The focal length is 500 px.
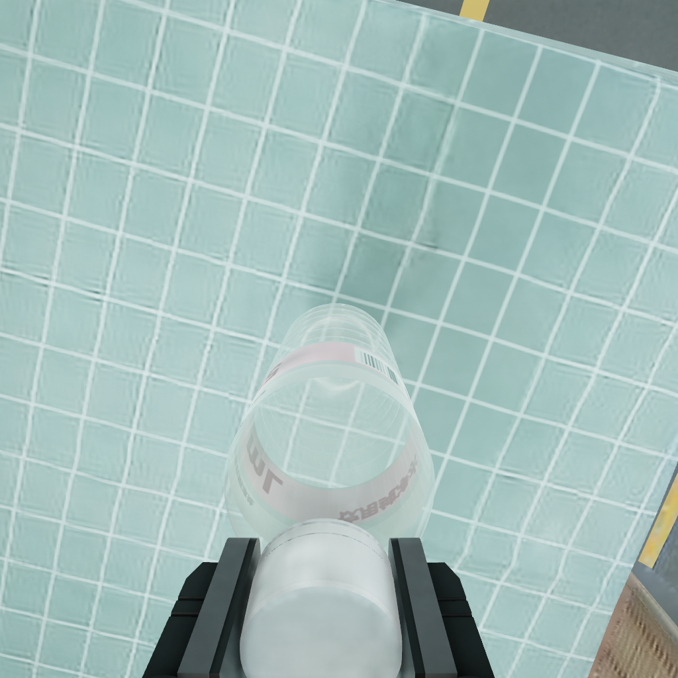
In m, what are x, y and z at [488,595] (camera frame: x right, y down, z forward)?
(0.121, 0.208, 0.403)

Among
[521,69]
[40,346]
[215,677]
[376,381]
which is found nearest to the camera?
[215,677]

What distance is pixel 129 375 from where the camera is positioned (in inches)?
14.42

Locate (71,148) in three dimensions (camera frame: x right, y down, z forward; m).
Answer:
(-0.178, -0.127, 0.332)

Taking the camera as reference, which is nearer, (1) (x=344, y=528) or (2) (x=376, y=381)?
(1) (x=344, y=528)

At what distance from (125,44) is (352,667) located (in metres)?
0.363

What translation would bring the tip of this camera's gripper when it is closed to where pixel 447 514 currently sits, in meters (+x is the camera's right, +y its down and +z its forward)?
(0.088, 0.081, 0.278)

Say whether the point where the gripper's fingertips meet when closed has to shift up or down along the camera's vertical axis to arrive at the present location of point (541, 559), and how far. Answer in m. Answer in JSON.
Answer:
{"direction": "down", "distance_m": 0.120}

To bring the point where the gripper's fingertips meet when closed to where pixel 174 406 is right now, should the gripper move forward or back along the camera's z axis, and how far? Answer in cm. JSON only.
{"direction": "forward", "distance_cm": 26.1}

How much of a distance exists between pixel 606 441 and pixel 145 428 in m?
0.346

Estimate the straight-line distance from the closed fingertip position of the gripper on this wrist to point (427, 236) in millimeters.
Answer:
271

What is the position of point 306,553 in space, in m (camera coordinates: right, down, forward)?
(-0.006, 0.042, 0.098)

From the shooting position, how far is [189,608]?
0.314 ft

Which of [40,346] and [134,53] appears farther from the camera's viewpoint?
[40,346]

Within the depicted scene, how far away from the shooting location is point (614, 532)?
15.33 inches

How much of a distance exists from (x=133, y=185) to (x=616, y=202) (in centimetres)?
32.6

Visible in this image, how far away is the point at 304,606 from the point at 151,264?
0.998 feet

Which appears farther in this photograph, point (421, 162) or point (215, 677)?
point (421, 162)

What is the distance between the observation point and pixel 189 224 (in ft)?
1.121

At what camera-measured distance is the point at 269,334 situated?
358 mm

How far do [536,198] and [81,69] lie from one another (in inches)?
12.20

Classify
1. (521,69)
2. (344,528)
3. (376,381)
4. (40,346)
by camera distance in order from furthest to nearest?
(40,346) → (521,69) → (376,381) → (344,528)

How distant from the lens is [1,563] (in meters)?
0.403

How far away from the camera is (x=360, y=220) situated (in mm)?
340

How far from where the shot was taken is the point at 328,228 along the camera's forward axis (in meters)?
0.341

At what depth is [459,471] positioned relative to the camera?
1.246 feet

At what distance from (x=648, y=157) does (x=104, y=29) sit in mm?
361
